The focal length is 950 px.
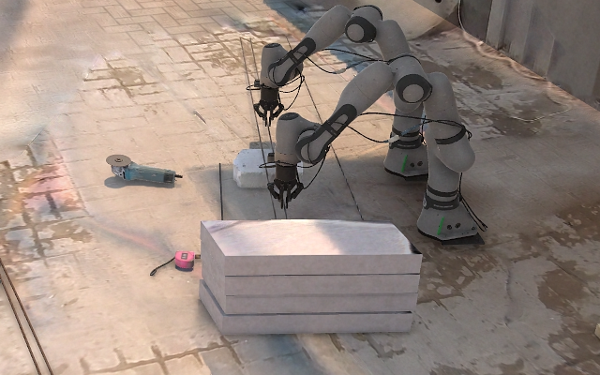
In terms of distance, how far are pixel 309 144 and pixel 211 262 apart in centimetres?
55.0

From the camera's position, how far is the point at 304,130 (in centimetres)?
326.6

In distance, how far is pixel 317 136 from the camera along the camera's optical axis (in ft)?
10.444

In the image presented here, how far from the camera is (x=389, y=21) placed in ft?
11.958

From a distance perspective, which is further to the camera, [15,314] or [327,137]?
[327,137]

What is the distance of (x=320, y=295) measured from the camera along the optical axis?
291.7 centimetres

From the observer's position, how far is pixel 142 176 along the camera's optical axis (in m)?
3.707

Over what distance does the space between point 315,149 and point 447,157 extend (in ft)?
1.527

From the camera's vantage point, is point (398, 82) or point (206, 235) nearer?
point (206, 235)

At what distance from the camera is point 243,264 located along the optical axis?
2.815 meters

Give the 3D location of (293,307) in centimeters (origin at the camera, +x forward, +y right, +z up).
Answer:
(293.0, -1.9, -37.2)

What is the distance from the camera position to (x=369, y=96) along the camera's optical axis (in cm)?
316.0

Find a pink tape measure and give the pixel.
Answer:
[187, 260]

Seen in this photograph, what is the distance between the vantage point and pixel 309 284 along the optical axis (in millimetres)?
2881

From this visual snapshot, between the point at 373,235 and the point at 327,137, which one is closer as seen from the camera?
the point at 373,235

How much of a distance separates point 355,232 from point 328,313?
26.5cm

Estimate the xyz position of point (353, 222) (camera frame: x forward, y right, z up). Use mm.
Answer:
(2996, 170, -111)

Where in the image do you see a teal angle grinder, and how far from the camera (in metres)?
(160,174), 3.700 metres

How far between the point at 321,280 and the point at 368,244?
0.184 metres
